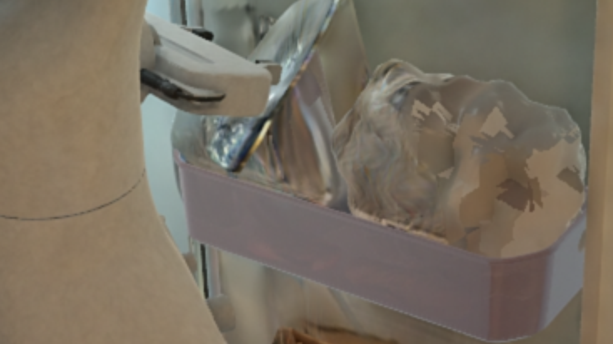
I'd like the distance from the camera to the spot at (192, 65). 4.0 feet
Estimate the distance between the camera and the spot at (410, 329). 5.1 feet
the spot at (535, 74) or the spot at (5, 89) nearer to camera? The spot at (5, 89)
